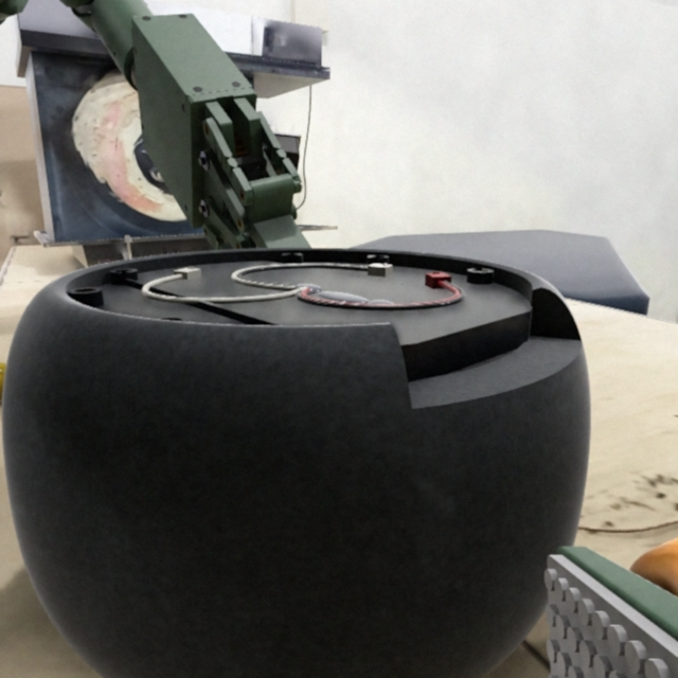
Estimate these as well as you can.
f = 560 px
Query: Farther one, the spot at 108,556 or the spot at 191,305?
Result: spot at 191,305
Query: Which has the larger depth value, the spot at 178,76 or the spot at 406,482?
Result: spot at 178,76
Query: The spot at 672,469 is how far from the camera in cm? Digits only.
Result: 25.2
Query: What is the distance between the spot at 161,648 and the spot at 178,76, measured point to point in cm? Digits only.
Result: 29.5
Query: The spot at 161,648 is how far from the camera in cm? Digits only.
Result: 10.5
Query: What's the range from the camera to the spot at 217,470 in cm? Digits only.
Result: 9.5
